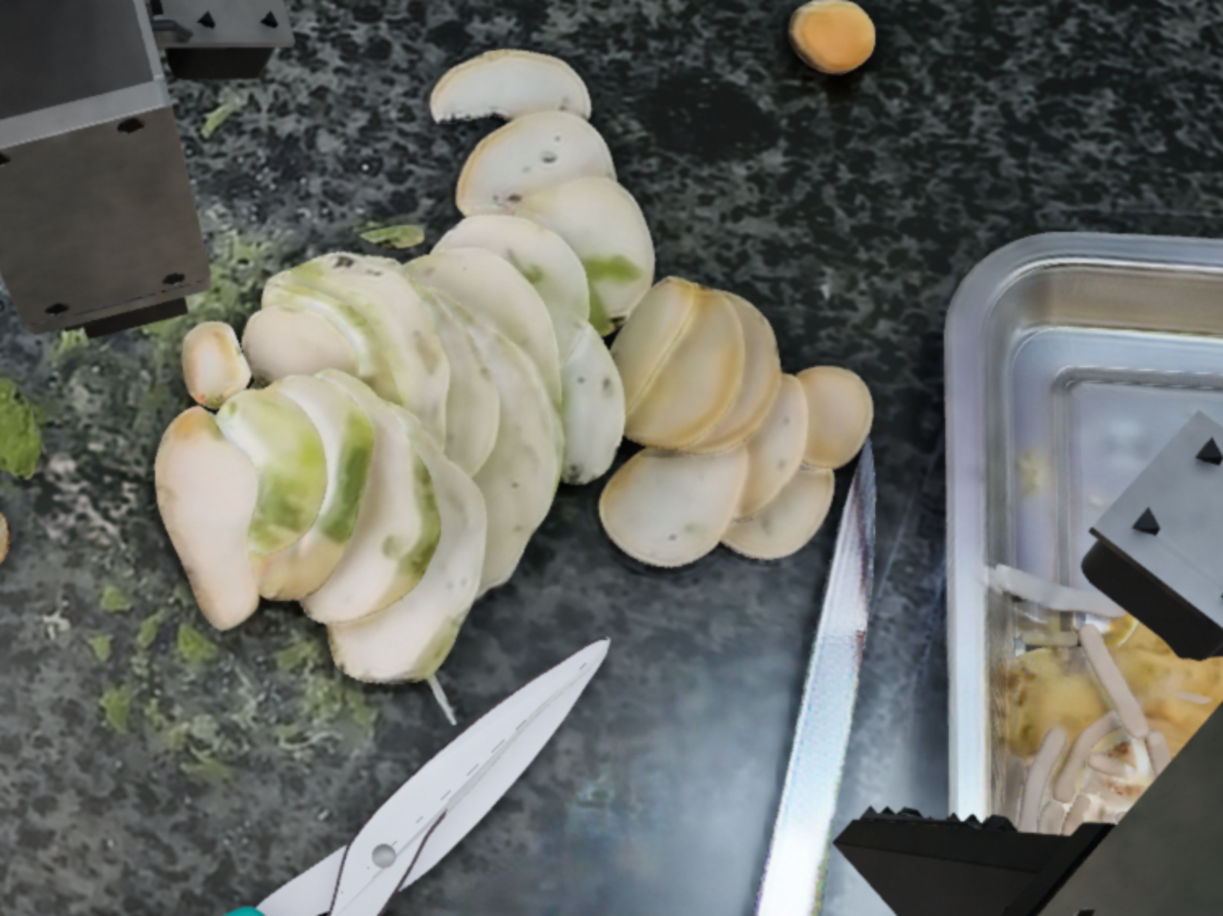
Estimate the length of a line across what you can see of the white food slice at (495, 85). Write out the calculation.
Actual span ≈ 5.0 cm
Opposite edges: (434, 87), (584, 83)
Apparent span = √((584 - 434)² + (87 - 83)²) = 150 px
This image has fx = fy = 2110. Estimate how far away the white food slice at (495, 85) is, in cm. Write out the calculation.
Depth = focal length · actual span / apparent span = 2110 · 5.0 / 150 = 70.3 cm
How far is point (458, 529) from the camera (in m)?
0.629
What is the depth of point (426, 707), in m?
0.638
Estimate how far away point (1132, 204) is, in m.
0.684
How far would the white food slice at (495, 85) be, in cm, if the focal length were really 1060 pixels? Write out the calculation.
Depth = focal length · actual span / apparent span = 1060 · 5.0 / 150 = 35.3 cm
